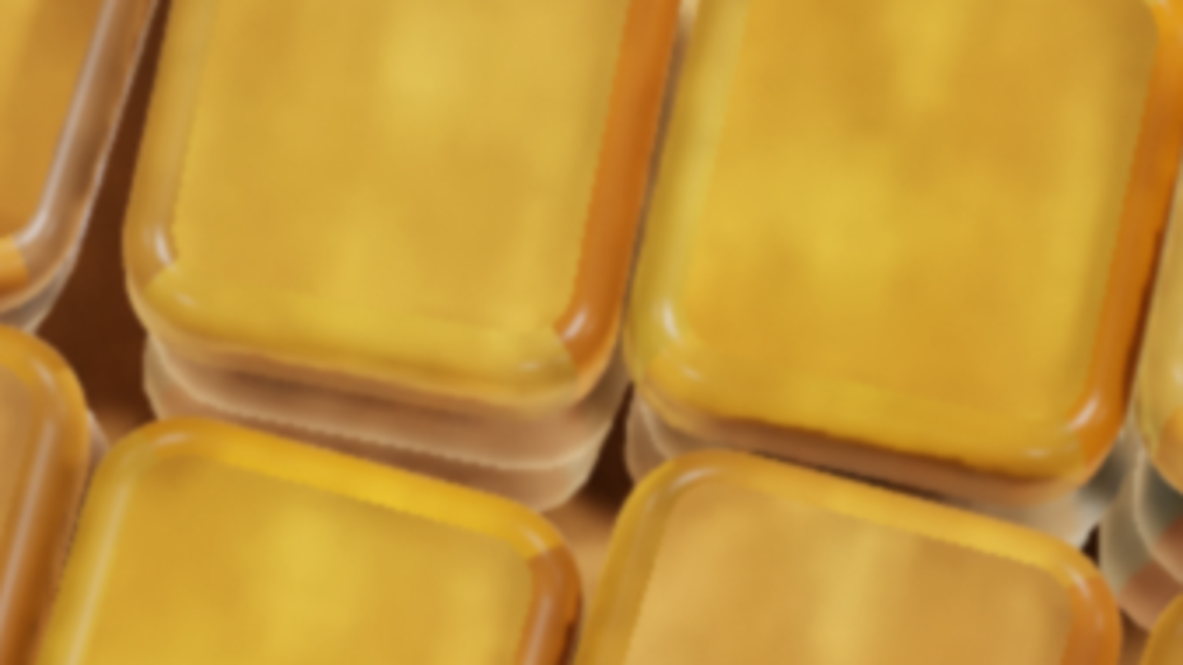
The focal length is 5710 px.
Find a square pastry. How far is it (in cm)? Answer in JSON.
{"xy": [880, 99], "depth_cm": 55.0}
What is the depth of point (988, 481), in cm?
54.8
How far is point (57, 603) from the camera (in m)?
0.55
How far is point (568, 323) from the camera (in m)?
0.55
